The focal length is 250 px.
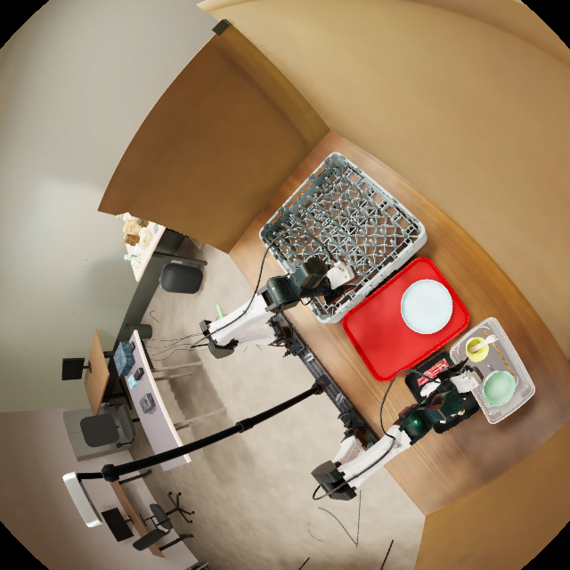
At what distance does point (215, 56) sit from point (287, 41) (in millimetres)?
261

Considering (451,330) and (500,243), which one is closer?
(500,243)

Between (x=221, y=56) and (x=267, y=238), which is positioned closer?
(x=221, y=56)

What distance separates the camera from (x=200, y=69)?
0.565 meters

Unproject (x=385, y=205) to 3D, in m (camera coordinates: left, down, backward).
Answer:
(-0.370, -0.295, -0.861)

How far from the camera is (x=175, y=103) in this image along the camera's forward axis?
612 millimetres

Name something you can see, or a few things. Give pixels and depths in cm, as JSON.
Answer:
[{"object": "green bowl", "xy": [500, 388], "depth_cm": 58.9}, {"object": "light blue plate", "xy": [425, 297], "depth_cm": 78.9}, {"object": "gray dishwasher rack", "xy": [337, 158], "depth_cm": 94.8}, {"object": "red tray", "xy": [401, 347], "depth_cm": 82.1}]

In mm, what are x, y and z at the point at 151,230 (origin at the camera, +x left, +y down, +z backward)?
(1117, -460, -1906)

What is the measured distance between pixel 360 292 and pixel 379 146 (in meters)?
0.525

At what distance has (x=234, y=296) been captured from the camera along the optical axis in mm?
2317

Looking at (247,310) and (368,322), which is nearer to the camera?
(247,310)

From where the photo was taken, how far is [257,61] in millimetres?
631

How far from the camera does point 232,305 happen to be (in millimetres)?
2327

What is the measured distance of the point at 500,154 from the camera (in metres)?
0.278

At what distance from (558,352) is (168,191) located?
60.69 inches

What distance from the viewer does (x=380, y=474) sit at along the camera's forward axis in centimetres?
143.4

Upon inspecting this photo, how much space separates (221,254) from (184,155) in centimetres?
171.6

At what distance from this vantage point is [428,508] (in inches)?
25.22
